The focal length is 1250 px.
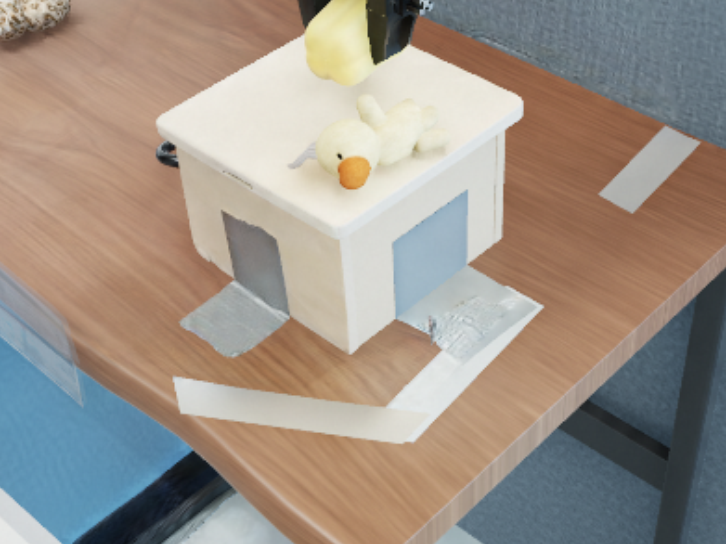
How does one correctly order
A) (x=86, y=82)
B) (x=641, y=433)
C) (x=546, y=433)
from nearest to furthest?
(x=546, y=433), (x=86, y=82), (x=641, y=433)

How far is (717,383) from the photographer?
92.6cm

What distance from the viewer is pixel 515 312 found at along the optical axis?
0.72 metres

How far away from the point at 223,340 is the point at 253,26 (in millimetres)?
346

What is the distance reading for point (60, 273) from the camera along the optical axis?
0.76 metres

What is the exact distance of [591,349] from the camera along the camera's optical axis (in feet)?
2.28

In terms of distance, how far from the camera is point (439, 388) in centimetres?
67.8

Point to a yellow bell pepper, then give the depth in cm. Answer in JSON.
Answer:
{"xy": [338, 21], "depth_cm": 66.7}

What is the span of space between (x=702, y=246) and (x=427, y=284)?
0.17 metres

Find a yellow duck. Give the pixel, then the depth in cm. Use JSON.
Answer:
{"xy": [337, 149], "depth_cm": 63.0}

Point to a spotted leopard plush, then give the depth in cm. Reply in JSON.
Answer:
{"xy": [0, 21], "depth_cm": 94.8}

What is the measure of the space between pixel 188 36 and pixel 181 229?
235mm

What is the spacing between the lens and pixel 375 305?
69.9 cm

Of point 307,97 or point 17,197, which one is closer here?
point 307,97

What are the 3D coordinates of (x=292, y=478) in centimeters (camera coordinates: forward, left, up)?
(63.7, 3.6, -10.5)

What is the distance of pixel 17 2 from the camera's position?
96.0cm

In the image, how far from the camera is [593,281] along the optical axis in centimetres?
73.6

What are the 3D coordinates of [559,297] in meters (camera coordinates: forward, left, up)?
(0.727, -0.114, -0.015)

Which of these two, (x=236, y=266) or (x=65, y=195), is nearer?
(x=236, y=266)

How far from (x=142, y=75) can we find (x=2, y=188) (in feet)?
0.50
